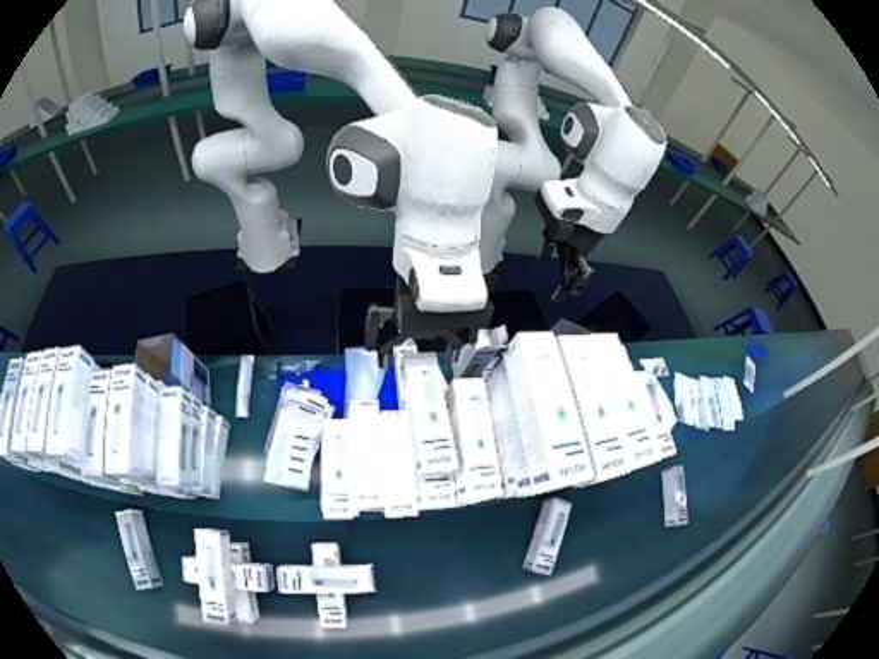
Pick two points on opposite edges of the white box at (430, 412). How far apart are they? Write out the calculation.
Real size ≈ 5.6 cm
Edge pixels: (407, 416), (447, 410)
Size in pixels = sqrt((447 - 407)^2 + (416 - 410)^2) = 40 px
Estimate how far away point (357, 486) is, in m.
0.46
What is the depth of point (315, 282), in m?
1.75
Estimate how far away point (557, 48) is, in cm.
43.9
